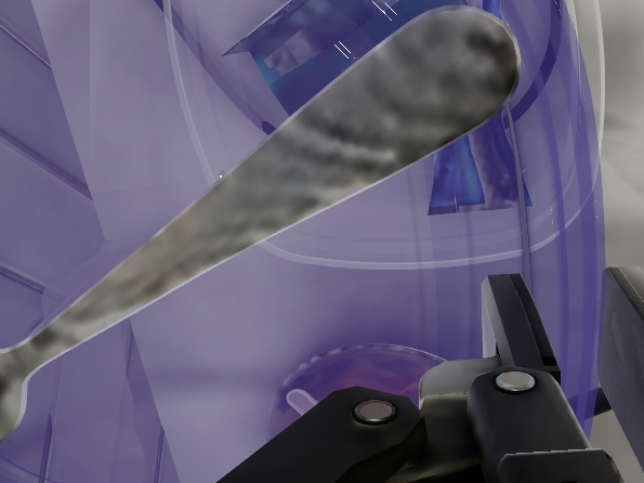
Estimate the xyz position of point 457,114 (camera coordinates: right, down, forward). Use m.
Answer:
(0.020, -0.019, 0.146)

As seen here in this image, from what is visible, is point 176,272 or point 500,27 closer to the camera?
point 500,27

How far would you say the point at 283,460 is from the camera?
0.110 metres

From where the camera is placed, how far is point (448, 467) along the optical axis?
4.62 inches

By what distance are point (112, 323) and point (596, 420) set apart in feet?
1.133

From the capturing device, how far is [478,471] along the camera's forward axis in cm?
11.8

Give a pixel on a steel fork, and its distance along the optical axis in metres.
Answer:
[394,116], 0.151 metres

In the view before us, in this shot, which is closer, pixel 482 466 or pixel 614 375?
pixel 482 466

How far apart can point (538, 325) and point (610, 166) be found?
0.966ft

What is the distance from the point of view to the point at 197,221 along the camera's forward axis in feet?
0.577

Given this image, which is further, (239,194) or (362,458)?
(239,194)

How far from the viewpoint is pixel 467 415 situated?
127mm

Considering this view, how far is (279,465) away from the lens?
109 mm

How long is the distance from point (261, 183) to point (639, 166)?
0.287m

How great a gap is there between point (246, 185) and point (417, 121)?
0.035 metres

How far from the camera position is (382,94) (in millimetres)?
151

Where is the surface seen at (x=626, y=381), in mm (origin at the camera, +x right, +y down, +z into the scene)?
(47, 22, 152)

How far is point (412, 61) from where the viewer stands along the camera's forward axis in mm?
145
